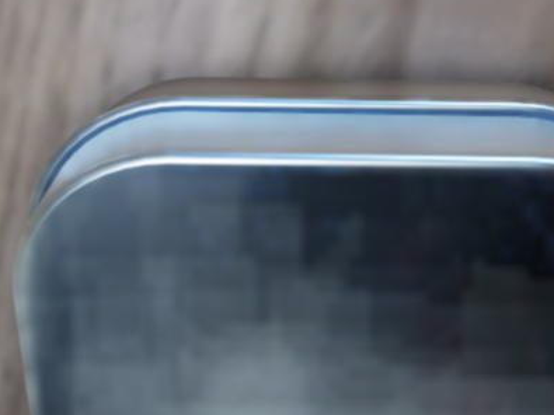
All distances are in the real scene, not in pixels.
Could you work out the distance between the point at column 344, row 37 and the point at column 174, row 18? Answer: 1.7 cm
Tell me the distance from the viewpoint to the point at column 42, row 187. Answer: 9.6 cm
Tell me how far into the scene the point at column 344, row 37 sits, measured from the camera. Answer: 10.1 cm
